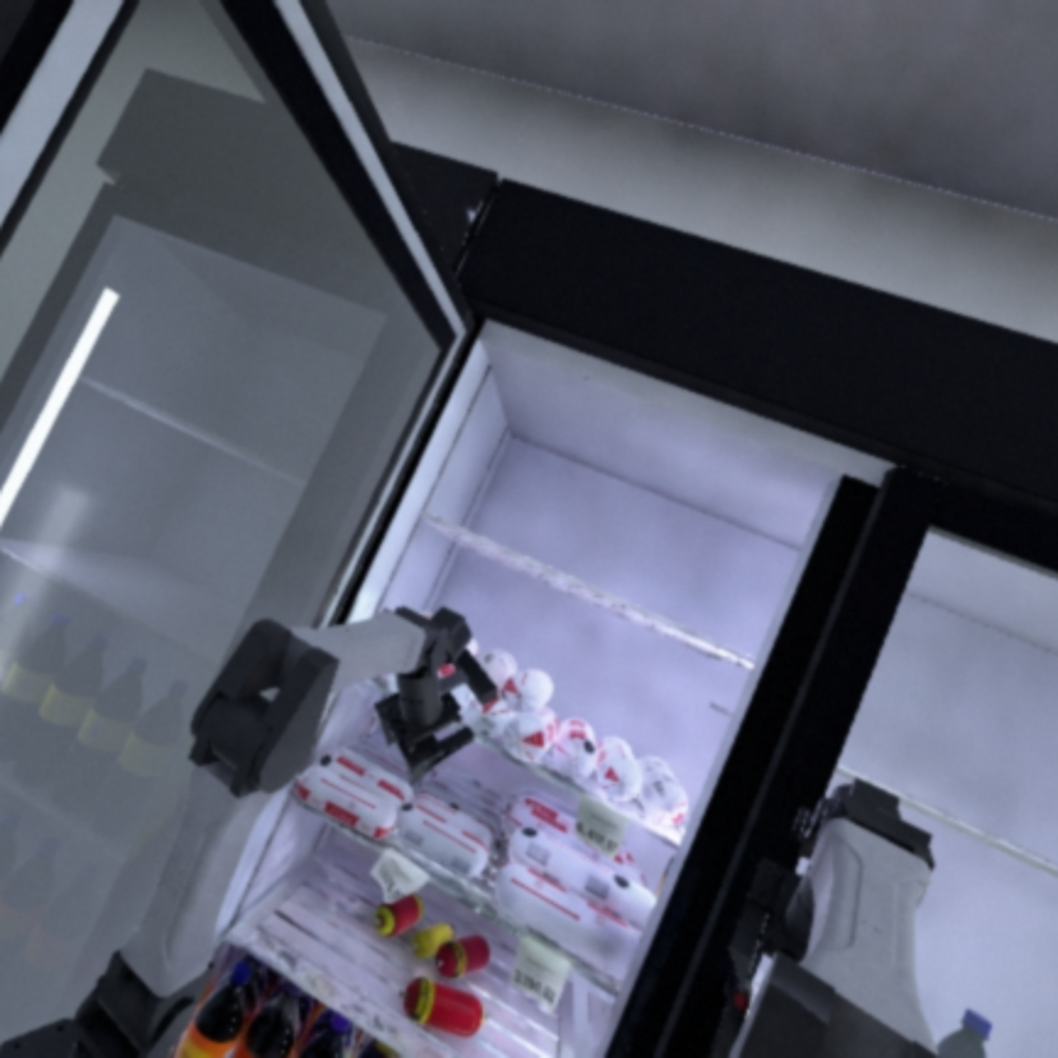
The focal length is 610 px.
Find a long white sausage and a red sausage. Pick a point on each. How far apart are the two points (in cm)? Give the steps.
Long white sausage: pixel (618, 890), depth ≈ 101.8 cm
Red sausage: pixel (422, 1000), depth ≈ 101.0 cm
Difference in the image plane ≈ 37.3 cm
Depth difference = 101.8 − 101.0 = 0.8 cm
Straight-line distance = √(difference in the image plane² + depth difference²) = √(37.3² + 0.8²) = 37.3 cm
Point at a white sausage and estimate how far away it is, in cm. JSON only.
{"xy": [312, 789], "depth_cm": 103.2}
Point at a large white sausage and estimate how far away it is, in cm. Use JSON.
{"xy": [667, 811], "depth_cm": 97.5}
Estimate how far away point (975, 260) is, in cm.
153.8
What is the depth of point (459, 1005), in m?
1.026
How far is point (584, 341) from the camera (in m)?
0.984
